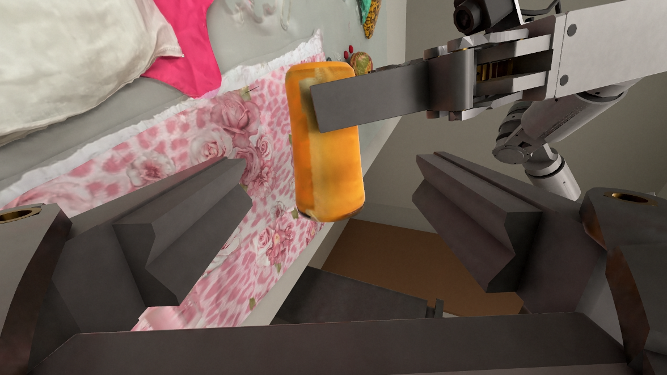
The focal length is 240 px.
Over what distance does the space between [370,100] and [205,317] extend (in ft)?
1.07

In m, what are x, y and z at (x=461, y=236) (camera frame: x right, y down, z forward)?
(0.037, 0.014, 0.068)

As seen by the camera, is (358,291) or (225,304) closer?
(225,304)

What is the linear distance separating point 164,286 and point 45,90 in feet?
0.59

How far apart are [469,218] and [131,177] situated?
0.857 ft

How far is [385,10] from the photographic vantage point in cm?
81.7

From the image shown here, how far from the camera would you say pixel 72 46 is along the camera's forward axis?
0.500ft

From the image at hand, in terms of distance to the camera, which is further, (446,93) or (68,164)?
(68,164)

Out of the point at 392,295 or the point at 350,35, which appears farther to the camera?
the point at 350,35

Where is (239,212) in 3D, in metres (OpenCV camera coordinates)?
(-0.035, 0.010, 0.092)

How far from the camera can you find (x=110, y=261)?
1.85 inches

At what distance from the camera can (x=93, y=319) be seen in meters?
0.04

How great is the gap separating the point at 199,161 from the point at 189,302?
0.530 ft

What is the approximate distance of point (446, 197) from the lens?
0.08 metres

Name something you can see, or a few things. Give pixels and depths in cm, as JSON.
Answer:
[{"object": "orange black patterned cloth", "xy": [376, 8], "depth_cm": 66.1}]

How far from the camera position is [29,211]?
0.132ft

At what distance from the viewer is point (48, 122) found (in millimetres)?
160

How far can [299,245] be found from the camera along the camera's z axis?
1.585ft
